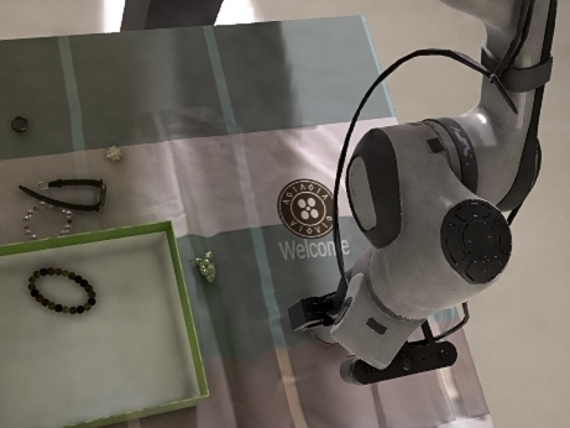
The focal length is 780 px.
1. nearer the camera? the dark bead bracelet at pixel (35, 295) or the surface at (397, 297)
surface at (397, 297)
2. Depth-wise, the black strap watch at pixel (74, 182) or the surface at (412, 178): which comes first?
surface at (412, 178)
3. Camera distance of the surface at (351, 298)? (Unit: inches) Number only.
30.8
4. What's the length of the vector from the dark bead bracelet at pixel (35, 295) to the black strap watch at pixel (74, 182)? (Unit: inches) Number only.
5.8
5. What distance separates the surface at (139, 27) from the camera? (Unit: inches) Number only.
54.4
6. Please identify which of the surface at (492, 1) and the surface at (71, 353) is nearest the camera.
surface at (492, 1)
